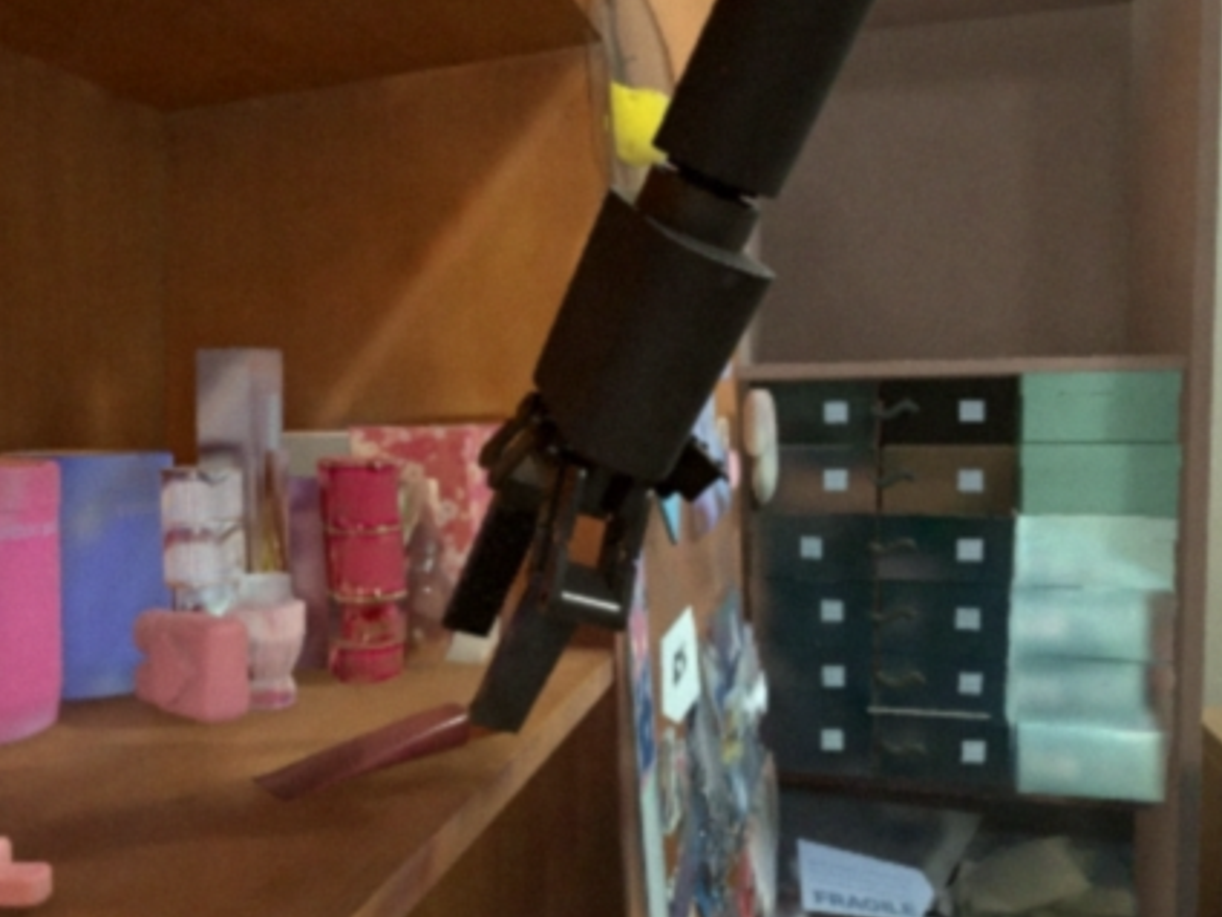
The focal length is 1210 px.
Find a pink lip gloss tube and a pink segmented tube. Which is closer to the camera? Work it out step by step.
Pink lip gloss tube: at (329, 771), depth ≈ 46.4 cm
Pink segmented tube: at (367, 543), depth ≈ 63.3 cm
Comparison: 46.4 < 63.3
Closer to the camera: pink lip gloss tube
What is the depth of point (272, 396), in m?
0.662
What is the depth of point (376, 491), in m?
0.637
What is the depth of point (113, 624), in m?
0.613
